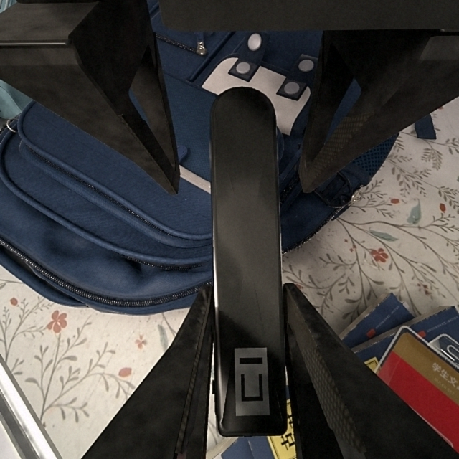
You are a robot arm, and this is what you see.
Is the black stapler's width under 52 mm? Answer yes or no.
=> Yes.
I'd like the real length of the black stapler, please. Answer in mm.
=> 135 mm.
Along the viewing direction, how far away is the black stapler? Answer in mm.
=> 94 mm.
